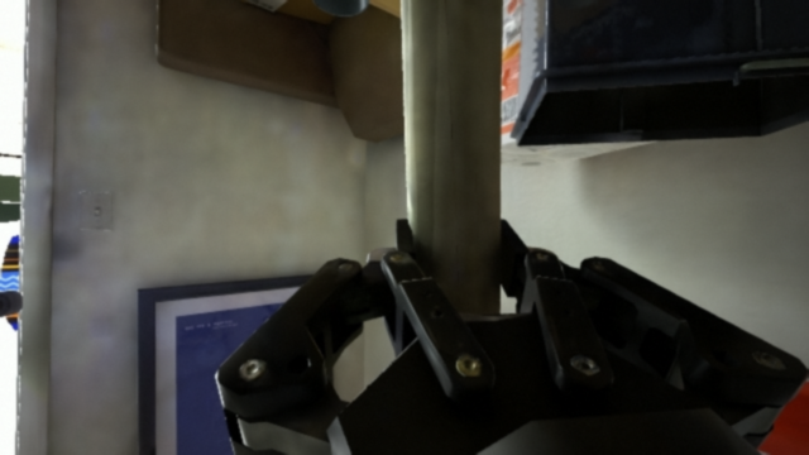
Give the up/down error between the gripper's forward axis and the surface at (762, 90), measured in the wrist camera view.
Nudge it 6.2 cm up.

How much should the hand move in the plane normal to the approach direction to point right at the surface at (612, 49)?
Correction is 10.5 cm right and 8.8 cm up.

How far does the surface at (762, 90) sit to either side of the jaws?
Around 30.0 cm right.

